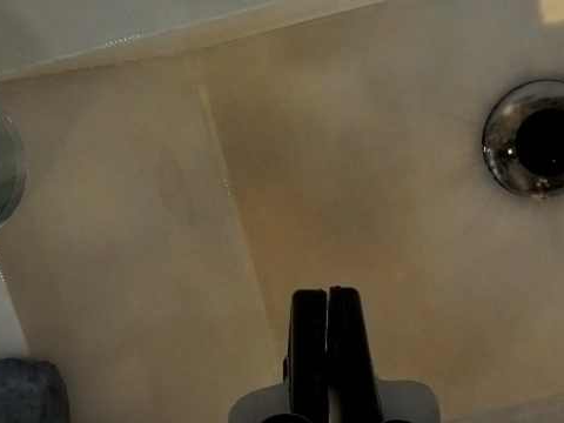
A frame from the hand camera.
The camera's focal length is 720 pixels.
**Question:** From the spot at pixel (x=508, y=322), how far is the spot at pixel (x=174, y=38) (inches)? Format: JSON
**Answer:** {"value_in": 10.8}

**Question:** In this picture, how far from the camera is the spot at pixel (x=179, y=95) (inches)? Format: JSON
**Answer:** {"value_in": 15.9}

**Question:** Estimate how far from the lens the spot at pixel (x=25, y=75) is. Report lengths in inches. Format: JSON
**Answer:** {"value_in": 12.5}

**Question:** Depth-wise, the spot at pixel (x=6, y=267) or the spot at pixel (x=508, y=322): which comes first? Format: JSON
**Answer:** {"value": "spot at pixel (x=6, y=267)"}

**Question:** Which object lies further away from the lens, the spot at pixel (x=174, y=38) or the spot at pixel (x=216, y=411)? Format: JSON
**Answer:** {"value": "spot at pixel (x=216, y=411)"}

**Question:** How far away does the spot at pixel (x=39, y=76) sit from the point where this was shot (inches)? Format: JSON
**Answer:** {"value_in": 13.0}

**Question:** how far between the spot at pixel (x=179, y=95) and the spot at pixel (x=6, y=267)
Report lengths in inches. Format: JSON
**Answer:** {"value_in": 5.6}

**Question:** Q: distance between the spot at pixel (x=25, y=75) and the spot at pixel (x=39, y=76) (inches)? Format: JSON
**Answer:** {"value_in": 0.5}

